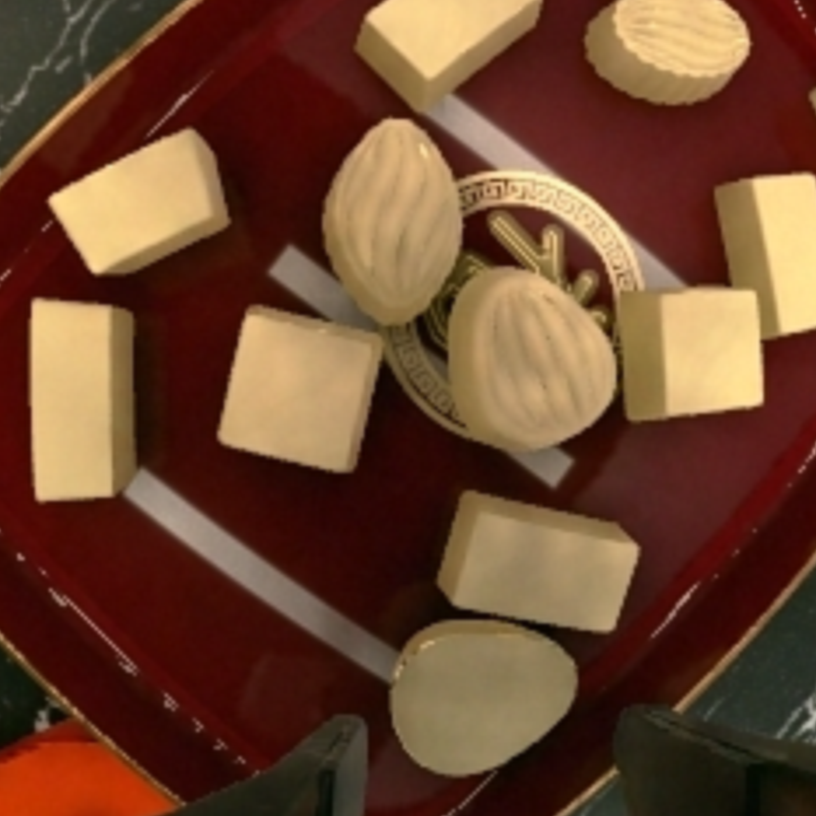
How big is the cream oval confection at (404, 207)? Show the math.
Physical size ≈ 2.9 cm
Edge pixels: (346, 286), (442, 157)
Size in pixels = √((442 − 346)² + (286 − 157)²) = 161 px
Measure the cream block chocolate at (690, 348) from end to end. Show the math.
Physical size ≈ 2.4 cm
Edge pixels: (687, 287), (695, 412)
Size in pixels = √((695 − 687)² + (412 − 287)²) = 125 px
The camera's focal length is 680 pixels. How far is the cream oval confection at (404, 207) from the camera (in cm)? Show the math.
Depth = focal length × physical size / size in pixels = 680 × 2.9 / 161 = 12.2 cm
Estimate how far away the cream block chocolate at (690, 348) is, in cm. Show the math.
Depth = focal length × physical size / size in pixels = 680 × 2.4 / 125 = 13.1 cm
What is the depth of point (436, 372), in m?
0.133
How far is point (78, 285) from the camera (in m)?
0.125
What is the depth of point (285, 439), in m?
0.114
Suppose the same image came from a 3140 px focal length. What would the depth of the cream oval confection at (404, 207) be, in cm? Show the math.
Depth = focal length × physical size / size in pixels = 3140 × 2.9 / 161 = 56.6 cm
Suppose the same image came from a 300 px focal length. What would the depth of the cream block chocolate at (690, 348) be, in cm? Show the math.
Depth = focal length × physical size / size in pixels = 300 × 2.4 / 125 = 5.8 cm
